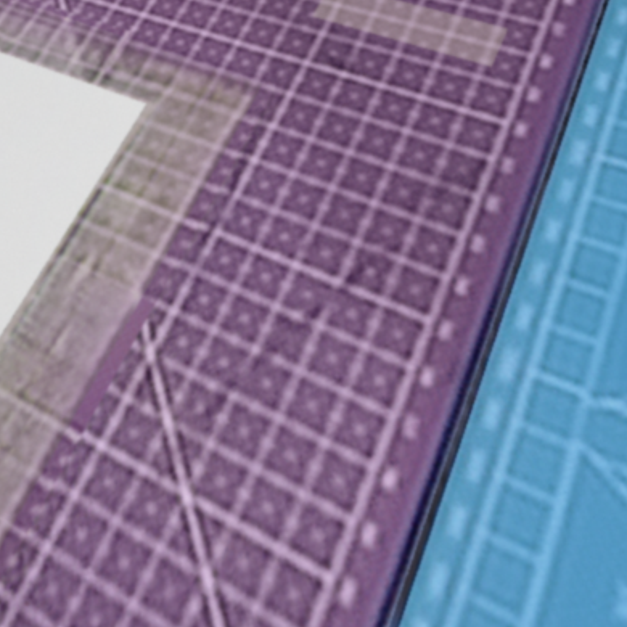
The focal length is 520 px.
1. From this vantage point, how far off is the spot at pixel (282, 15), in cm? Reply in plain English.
The camera is separated from the spot at pixel (282, 15) by 12.9 cm.
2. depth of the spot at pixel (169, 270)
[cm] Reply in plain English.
From the viewpoint of this photo, the spot at pixel (169, 270) is 11.4 cm away.
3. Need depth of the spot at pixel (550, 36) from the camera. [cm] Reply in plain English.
The estimated depth of the spot at pixel (550, 36) from the camera is 12.3 cm.
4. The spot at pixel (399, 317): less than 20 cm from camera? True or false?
True
